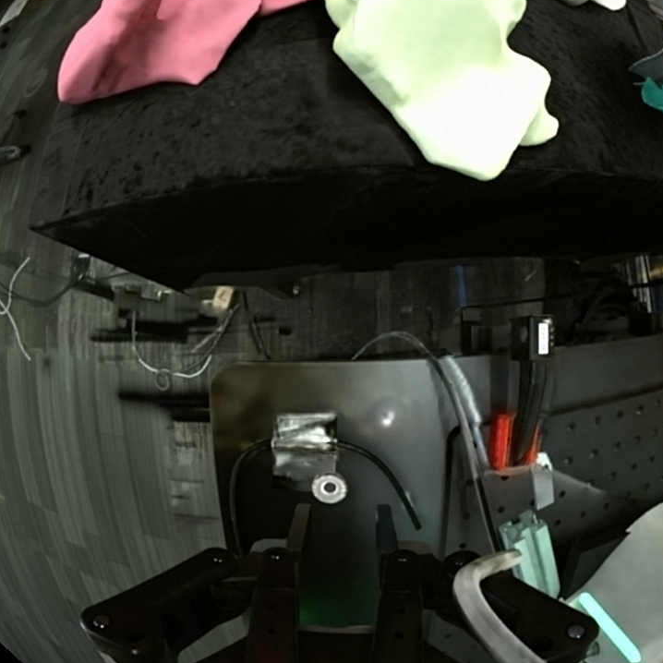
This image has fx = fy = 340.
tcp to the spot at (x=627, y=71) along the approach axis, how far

4.5 cm

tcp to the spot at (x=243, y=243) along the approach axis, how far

14.5 cm

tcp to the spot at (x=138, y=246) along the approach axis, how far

11.4 cm

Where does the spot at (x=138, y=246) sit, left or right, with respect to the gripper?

left

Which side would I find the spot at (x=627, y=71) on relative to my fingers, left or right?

right

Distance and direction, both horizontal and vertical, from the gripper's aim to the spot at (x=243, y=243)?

left: 9.2 cm, then up: 16.1 cm

